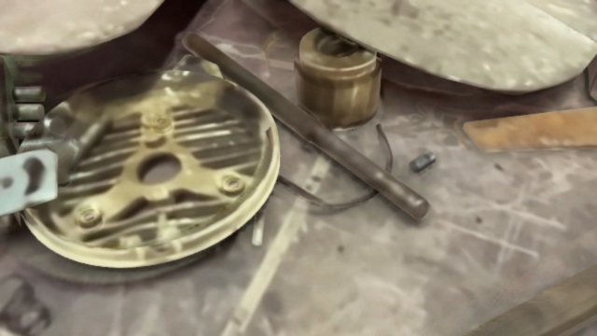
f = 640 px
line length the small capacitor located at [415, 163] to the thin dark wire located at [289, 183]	5.9 cm
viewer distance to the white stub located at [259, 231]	27.5 cm
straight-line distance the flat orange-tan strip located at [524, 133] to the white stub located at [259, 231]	14.2 cm
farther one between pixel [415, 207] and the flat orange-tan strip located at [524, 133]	the flat orange-tan strip located at [524, 133]
